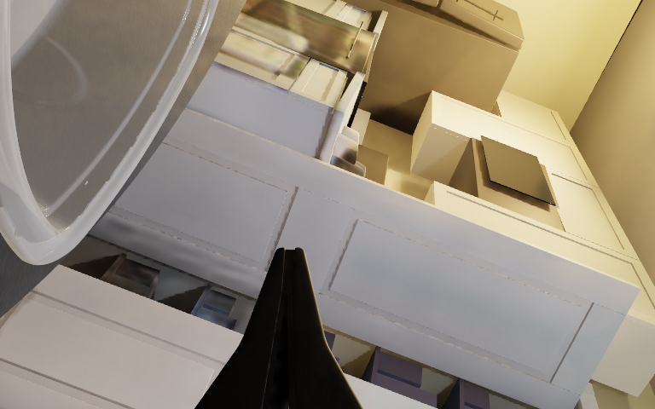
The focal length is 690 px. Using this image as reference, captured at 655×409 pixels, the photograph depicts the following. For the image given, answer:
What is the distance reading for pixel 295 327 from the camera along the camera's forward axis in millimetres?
127

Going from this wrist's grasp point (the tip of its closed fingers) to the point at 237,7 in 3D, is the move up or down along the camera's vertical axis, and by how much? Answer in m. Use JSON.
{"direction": "up", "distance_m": 0.196}

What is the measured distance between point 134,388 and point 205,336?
0.251 metres

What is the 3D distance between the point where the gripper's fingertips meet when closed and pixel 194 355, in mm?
1851

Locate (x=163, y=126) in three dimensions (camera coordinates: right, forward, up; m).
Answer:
(-0.127, 0.536, 0.060)

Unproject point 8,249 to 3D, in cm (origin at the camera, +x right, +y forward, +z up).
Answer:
(-15.4, 33.4, -2.2)

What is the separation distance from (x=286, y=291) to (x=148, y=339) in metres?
1.878

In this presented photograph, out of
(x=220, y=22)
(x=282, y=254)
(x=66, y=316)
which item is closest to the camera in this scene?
(x=282, y=254)

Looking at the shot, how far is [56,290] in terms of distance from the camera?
192.1cm

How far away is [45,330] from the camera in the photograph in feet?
5.999

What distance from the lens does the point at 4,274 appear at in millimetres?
341

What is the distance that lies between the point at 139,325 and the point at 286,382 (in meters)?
1.878

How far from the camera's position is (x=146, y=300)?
1.985 m

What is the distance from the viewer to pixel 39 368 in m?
1.750

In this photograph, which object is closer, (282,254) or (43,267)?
(282,254)

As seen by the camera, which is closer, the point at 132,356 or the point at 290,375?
the point at 290,375

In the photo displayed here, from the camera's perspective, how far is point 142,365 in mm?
1837

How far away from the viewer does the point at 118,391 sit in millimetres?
1768

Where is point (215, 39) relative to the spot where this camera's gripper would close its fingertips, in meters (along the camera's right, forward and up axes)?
(-0.089, 0.448, 0.157)

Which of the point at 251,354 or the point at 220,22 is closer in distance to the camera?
the point at 251,354

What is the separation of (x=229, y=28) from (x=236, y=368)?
0.560m

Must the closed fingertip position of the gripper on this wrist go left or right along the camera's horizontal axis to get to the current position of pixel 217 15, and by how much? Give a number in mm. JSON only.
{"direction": "left", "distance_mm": 84}

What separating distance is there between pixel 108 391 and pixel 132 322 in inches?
8.63

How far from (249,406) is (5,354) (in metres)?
1.857

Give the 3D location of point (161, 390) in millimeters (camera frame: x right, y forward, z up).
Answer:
(-433, 1804, -486)

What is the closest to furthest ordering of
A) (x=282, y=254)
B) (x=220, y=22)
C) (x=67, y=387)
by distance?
(x=282, y=254) < (x=220, y=22) < (x=67, y=387)

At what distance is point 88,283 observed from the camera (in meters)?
1.968
